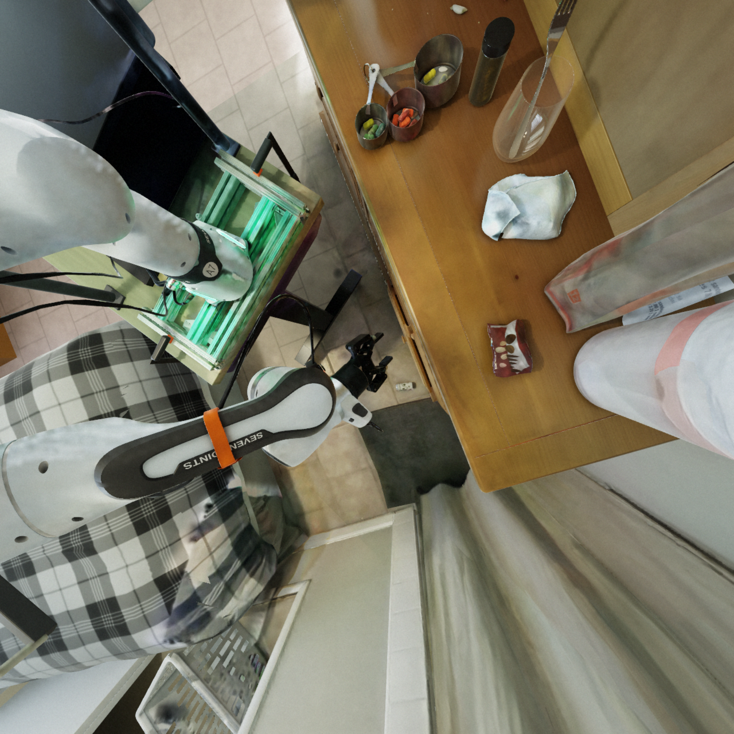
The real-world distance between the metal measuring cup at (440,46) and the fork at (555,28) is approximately twenty-one centimetres.
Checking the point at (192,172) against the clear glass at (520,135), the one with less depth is the clear glass at (520,135).
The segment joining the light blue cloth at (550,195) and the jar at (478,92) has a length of twenty-three centimetres.
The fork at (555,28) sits thirty centimetres from the camera.
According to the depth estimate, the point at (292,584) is one hundred eighteen centimetres from the camera.
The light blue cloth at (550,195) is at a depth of forty centimetres.
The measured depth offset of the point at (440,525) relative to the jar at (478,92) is sixty-five centimetres.
